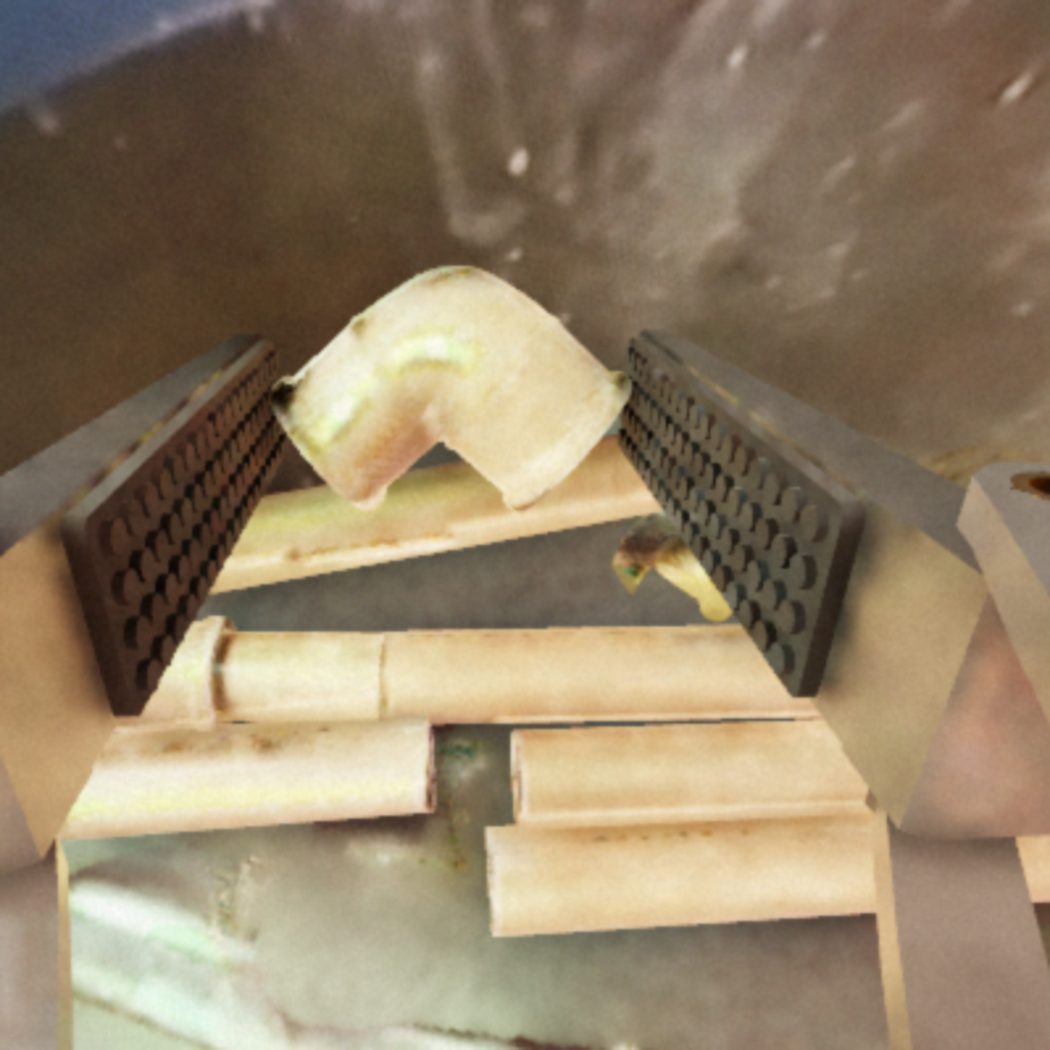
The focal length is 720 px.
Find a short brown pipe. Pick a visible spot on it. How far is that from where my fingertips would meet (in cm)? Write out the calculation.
Where the fingertips would meet: at (453, 389), depth ≈ 13.0 cm
Short brown pipe: at (380, 782), depth ≈ 13.7 cm
Ahead = object depth - fingertip depth = 13.7 - 13.0 = 0.7 cm
Right of the fingertips ≈ -1.4 cm
Down from the fingertips ≈ 7.4 cm
Distance = sqrt(ahead^2 + right^2 + down^2) = sqrt(0.7^2 + (-1.4)^2 + 7.4^2) = 7.6 cm
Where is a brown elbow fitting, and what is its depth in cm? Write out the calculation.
Pixel: (488, 398)
Edges: (348, 502), (543, 307)
Apparent span = sqrt((543 - 348)^2 + (502 - 307)^2) = 276 px
Physical span ≈ 4.3 cm
Distance from the camera = focal length * physical span / apparent span = 720 * 4.3 / 276 = 11.2 cm
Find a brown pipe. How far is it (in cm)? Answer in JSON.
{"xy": [677, 890], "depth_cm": 13.1}
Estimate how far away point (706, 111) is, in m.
0.108
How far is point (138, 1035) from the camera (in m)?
0.141
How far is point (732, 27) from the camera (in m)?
0.096
